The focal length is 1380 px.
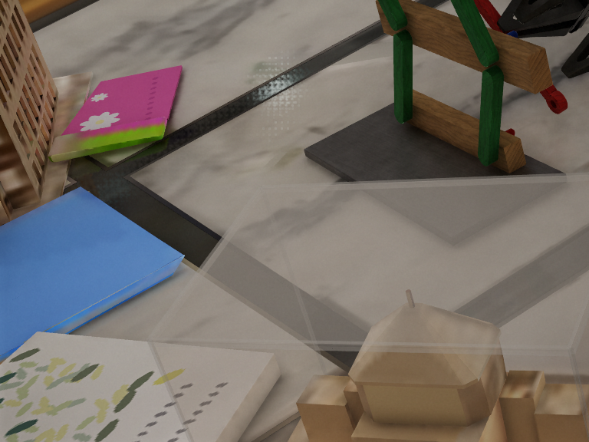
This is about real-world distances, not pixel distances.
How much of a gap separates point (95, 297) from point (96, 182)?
0.27 meters

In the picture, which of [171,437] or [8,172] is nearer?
[171,437]

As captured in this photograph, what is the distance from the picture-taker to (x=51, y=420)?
44.41 inches

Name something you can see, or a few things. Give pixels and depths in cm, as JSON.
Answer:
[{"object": "red brace", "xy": [553, 99], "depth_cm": 133.2}, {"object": "pink booklet", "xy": [144, 115], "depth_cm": 165.1}]

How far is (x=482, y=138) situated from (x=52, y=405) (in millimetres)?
455

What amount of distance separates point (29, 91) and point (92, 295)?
40.8 centimetres

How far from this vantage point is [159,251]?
4.394 ft

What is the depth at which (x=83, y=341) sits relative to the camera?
121.8 centimetres

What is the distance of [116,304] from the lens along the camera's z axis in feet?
4.25

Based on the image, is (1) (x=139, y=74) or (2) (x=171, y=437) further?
(1) (x=139, y=74)

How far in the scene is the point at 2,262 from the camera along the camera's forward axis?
140.3cm

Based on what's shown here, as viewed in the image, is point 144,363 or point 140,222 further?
point 140,222

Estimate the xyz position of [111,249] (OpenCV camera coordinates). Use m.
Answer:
(-0.182, 0.028, 1.369)

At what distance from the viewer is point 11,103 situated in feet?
5.02

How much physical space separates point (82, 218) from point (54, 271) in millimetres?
93

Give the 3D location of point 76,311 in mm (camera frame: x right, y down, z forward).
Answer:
(-204, 85, 1287)

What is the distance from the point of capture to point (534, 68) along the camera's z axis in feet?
3.81

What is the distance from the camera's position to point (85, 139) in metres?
1.62
